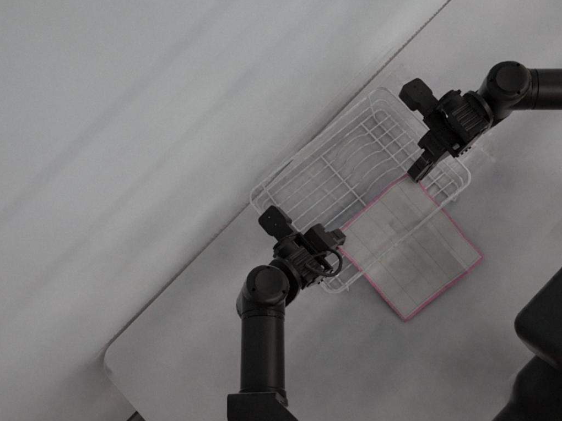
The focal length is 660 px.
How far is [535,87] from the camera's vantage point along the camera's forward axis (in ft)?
3.806

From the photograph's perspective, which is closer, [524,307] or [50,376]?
[524,307]

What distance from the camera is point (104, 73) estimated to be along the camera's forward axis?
2.830ft

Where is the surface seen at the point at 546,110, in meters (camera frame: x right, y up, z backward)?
(0.615, 0.231, -1.516)

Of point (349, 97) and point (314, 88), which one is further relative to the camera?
point (349, 97)

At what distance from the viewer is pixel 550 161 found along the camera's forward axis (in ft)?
4.868

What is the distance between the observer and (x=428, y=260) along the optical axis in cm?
142.9

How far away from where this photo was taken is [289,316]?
1.481m

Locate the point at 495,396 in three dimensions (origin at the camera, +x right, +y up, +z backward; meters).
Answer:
(0.448, -0.389, -1.371)

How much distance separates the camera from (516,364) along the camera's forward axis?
1381mm

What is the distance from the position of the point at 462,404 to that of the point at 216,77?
0.848m

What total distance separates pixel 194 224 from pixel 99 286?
0.816 feet

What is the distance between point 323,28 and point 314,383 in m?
0.749

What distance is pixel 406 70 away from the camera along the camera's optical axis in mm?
1597

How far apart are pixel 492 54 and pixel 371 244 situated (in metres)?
0.568

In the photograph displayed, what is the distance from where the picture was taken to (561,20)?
5.152 feet

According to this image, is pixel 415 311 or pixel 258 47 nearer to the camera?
pixel 258 47
